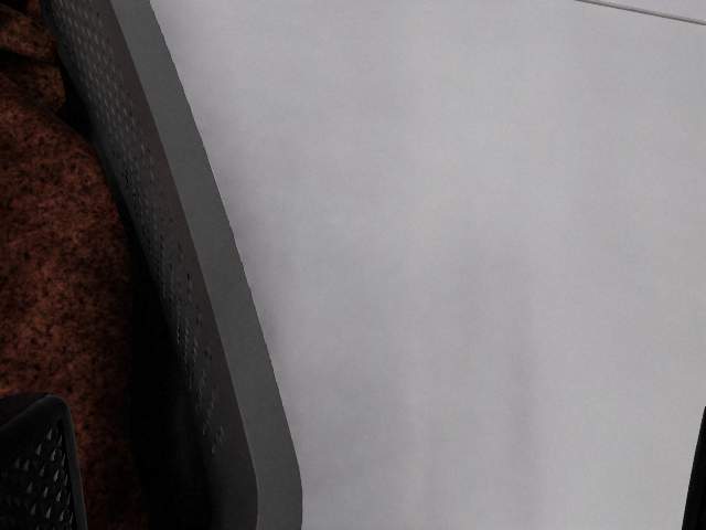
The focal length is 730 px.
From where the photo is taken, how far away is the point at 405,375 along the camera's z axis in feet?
1.175

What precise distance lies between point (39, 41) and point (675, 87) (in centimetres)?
37.4

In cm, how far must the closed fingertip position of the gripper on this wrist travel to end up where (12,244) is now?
19.7

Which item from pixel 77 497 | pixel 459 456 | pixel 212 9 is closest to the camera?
pixel 77 497

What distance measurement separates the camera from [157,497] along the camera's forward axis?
0.908 ft

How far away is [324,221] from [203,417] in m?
0.142

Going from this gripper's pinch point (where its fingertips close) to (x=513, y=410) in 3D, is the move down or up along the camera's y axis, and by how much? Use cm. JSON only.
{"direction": "down", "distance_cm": 5.1}

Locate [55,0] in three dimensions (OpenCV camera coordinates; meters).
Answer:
(-0.127, -0.113, 0.313)

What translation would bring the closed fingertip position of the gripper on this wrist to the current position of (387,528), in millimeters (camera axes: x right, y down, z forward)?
(12, 98, 253)

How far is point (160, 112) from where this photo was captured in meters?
0.191

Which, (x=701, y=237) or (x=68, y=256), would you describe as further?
(x=701, y=237)

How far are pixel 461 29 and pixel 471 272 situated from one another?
0.516 feet

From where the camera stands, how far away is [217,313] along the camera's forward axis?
0.175 metres

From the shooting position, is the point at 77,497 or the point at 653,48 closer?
the point at 77,497

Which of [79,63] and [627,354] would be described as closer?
[79,63]

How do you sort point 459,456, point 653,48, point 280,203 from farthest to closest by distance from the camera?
1. point 653,48
2. point 280,203
3. point 459,456

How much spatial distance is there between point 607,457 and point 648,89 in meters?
0.233

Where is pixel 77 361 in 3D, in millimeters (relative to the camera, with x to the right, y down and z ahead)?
(-87, 31, 232)

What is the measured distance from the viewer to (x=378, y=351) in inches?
14.16

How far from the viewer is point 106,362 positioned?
0.771 feet

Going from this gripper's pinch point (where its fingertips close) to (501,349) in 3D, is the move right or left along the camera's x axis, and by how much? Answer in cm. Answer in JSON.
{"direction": "right", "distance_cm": 7.3}

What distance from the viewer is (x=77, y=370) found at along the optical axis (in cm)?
23.2

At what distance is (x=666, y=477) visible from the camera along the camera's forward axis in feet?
1.212

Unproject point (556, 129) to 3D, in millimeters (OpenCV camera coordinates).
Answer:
(120, -80, 432)

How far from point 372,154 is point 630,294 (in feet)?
0.531

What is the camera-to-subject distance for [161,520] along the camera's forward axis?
0.897 ft

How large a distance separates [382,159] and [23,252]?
0.211 meters
